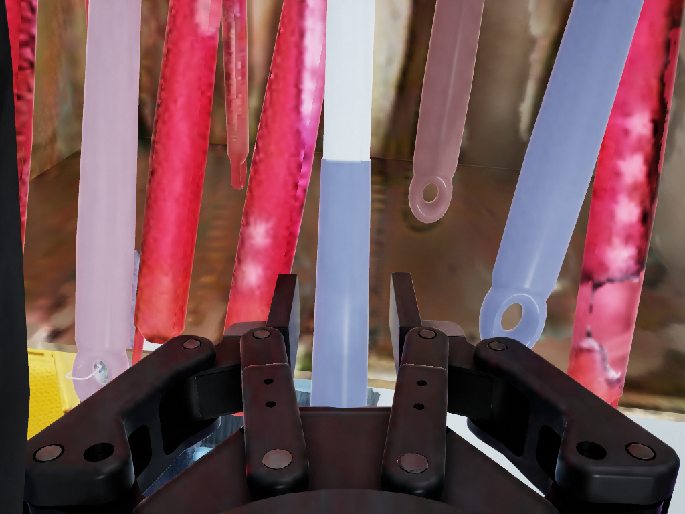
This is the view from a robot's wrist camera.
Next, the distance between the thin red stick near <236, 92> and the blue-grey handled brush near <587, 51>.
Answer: 8.8 inches.
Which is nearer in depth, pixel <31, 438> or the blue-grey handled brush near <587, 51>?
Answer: Pixel <31, 438>.
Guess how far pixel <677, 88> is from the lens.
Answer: 13.8 inches.
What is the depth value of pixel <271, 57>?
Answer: 17.9 inches.
